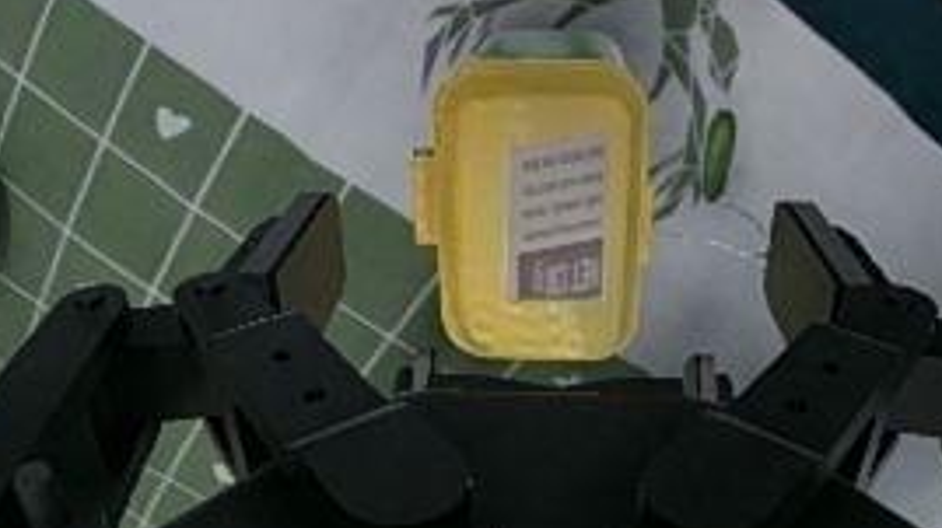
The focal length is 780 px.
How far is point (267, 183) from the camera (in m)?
0.285
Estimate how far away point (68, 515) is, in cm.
7.1
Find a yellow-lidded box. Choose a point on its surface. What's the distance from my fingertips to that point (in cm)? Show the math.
Where the fingertips would meet: at (555, 229), depth ≈ 15.6 cm
Yellow-lidded box: at (516, 257), depth ≈ 20.9 cm
Ahead = object depth - fingertip depth = 20.9 - 15.6 = 5.3 cm
Right of the fingertips ≈ -0.8 cm
Down from the fingertips ≈ 1.0 cm
Total distance = √(ahead² + right² + down²) = √(5.3² + (-0.8)² + 1.0²) = 5.5 cm
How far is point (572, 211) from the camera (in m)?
0.204
